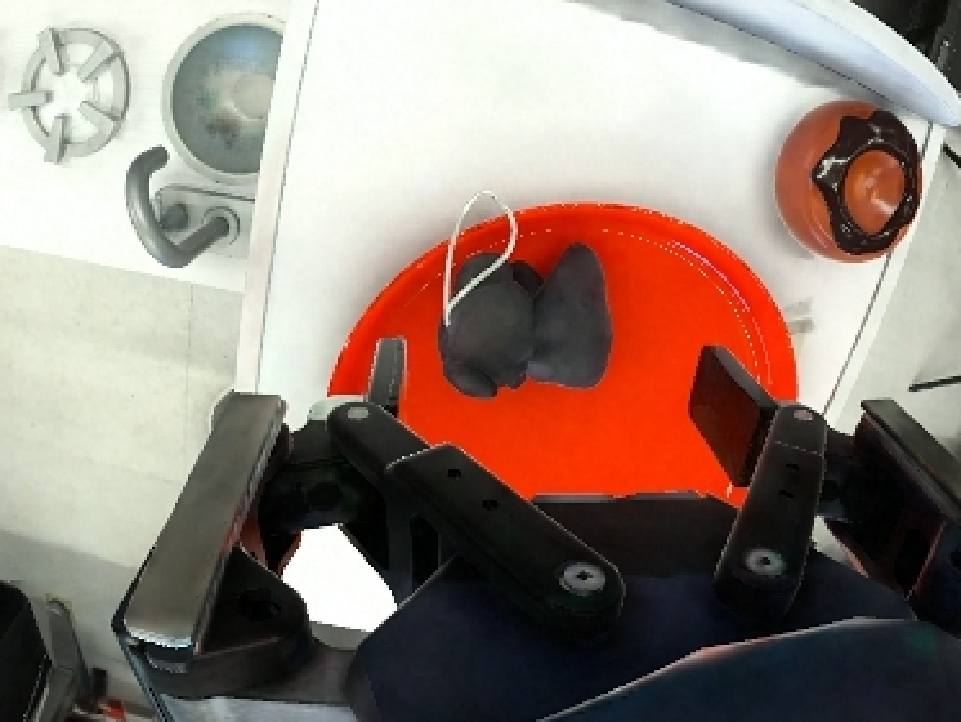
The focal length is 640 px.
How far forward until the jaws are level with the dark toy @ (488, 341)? ~1.2 cm
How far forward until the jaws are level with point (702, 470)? ~5.3 cm
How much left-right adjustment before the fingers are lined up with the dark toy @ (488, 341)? left by 1.6 cm
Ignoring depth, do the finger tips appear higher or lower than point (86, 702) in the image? higher
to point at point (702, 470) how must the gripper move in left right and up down right by 8.0 cm, down by 7.8 cm
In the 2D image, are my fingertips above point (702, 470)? yes
